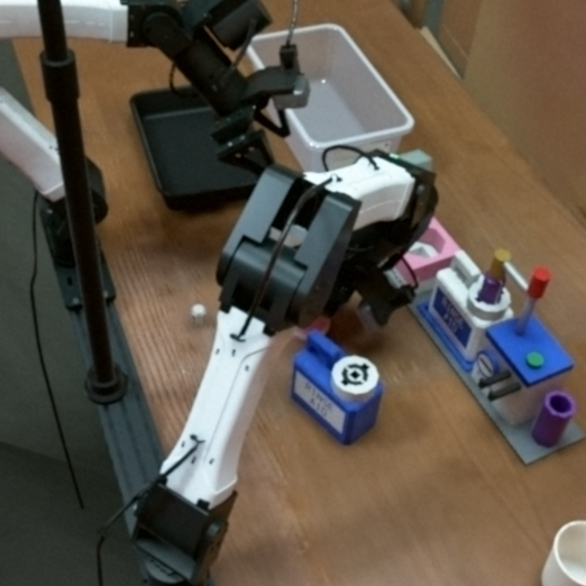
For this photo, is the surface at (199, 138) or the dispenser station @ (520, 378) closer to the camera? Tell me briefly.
The dispenser station @ (520, 378) is closer to the camera.
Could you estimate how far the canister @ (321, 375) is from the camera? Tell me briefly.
I'd estimate 107.4 cm.
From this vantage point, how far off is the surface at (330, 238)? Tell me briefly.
The camera is 76.9 cm from the surface at (330, 238).
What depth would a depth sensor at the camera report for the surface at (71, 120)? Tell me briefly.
The camera is 80.0 cm from the surface at (71, 120).
